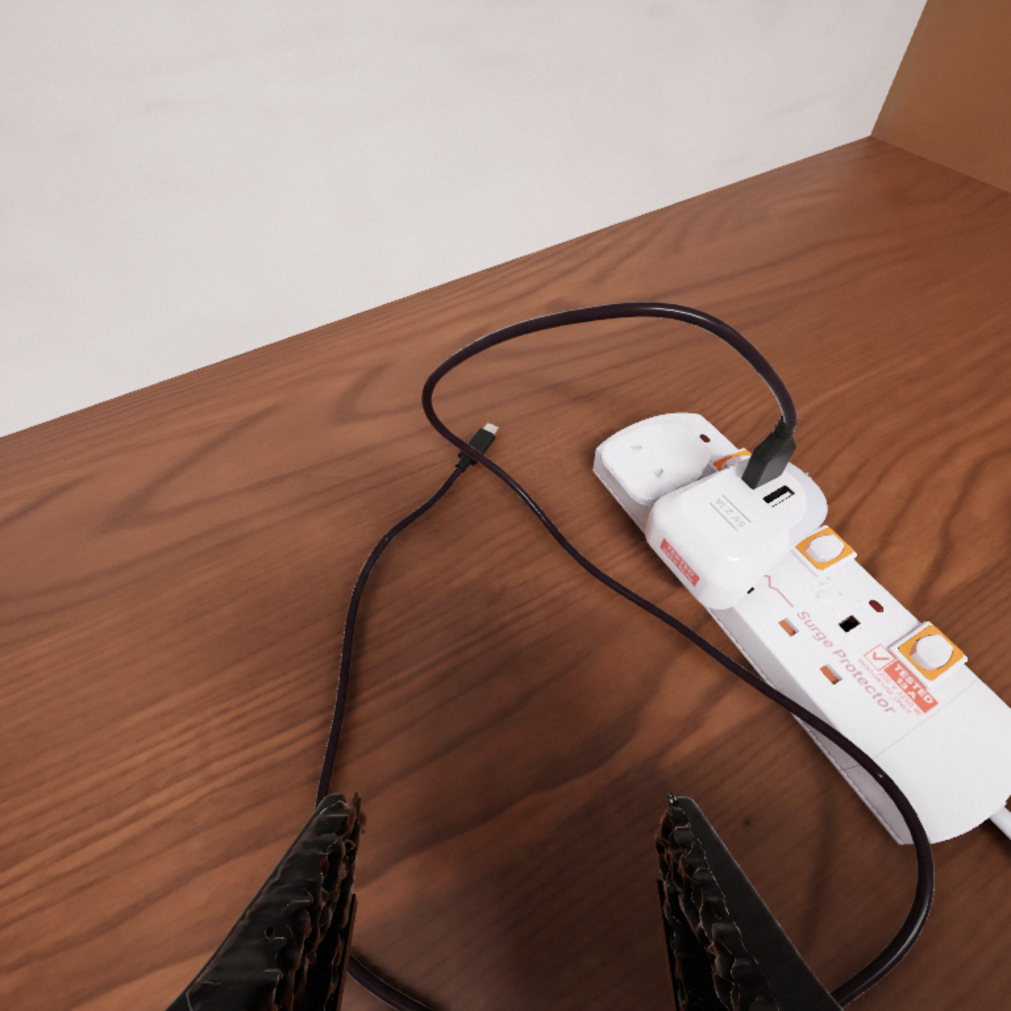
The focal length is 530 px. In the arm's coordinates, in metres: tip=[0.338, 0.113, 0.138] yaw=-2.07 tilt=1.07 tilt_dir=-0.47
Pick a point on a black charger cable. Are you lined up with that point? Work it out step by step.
Black charger cable: at (861, 980)
Going straight down, the gripper lands at: (521, 835)
Gap right in the picture ≈ 0.104 m
Gap up in the picture ≈ -0.038 m
Picture right, in the arm's axes = (cos(yaw), sin(yaw)) = (cos(-2.07), sin(-2.07)) = (-0.479, -0.878)
Picture up, in the arm's axes = (-sin(yaw), cos(yaw)) = (0.878, -0.479)
Move = gap right * picture right + gap up * picture up = 0.104 * (-0.479, -0.878) + (-0.038) * (0.878, -0.479) = (-0.083, -0.073) m
Target = tip + move = (0.338, 0.113) + (-0.083, -0.073) = (0.255, 0.040) m
Distance to move = sqrt((-0.083)^2 + (-0.073)^2) = 0.111 m
Lined up (within 0.02 m)? 0.111 >= 0.02, so no
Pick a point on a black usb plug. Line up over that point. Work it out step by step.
Black usb plug: at (781, 448)
Going straight down, the gripper lands at: (521, 835)
Gap right in the picture ≈ 0.101 m
Gap up in the picture ≈ 0.120 m
Picture right, in the arm's axes = (cos(yaw), sin(yaw)) = (cos(-2.07), sin(-2.07)) = (-0.479, -0.878)
Picture up, in the arm's axes = (-sin(yaw), cos(yaw)) = (0.878, -0.479)
Move = gap right * picture right + gap up * picture up = 0.101 * (-0.479, -0.878) + 0.120 * (0.878, -0.479) = (0.057, -0.146) m
Target = tip + move = (0.338, 0.113) + (0.057, -0.146) = (0.395, -0.033) m
Distance to move = sqrt(0.057^2 + (-0.146)^2) = 0.157 m
Lined up already (within 0.02 m)? 0.157 >= 0.02, so no
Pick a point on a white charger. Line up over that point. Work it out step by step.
White charger: at (712, 535)
Going straight down, the gripper lands at: (521, 835)
Gap right in the picture ≈ 0.078 m
Gap up in the picture ≈ 0.098 m
Picture right, in the arm's axes = (cos(yaw), sin(yaw)) = (cos(-2.07), sin(-2.07)) = (-0.479, -0.878)
Picture up, in the arm's axes = (-sin(yaw), cos(yaw)) = (0.878, -0.479)
Move = gap right * picture right + gap up * picture up = 0.078 * (-0.479, -0.878) + 0.098 * (0.878, -0.479) = (0.049, -0.115) m
Target = tip + move = (0.338, 0.113) + (0.049, -0.115) = (0.387, -0.002) m
Distance to move = sqrt(0.049^2 + (-0.115)^2) = 0.125 m
Lined up already (within 0.02 m)? 0.125 >= 0.02, so no
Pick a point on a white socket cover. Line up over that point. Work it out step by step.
White socket cover: at (664, 457)
Going straight down, the gripper lands at: (521, 835)
Gap right in the picture ≈ 0.074 m
Gap up in the picture ≈ 0.159 m
Picture right, in the arm's axes = (cos(yaw), sin(yaw)) = (cos(-2.07), sin(-2.07)) = (-0.479, -0.878)
Picture up, in the arm's axes = (-sin(yaw), cos(yaw)) = (0.878, -0.479)
Move = gap right * picture right + gap up * picture up = 0.074 * (-0.479, -0.878) + 0.159 * (0.878, -0.479) = (0.104, -0.141) m
Target = tip + move = (0.338, 0.113) + (0.104, -0.141) = (0.442, -0.028) m
Distance to move = sqrt(0.104^2 + (-0.141)^2) = 0.175 m
Lined up already (within 0.02 m)? 0.175 >= 0.02, so no
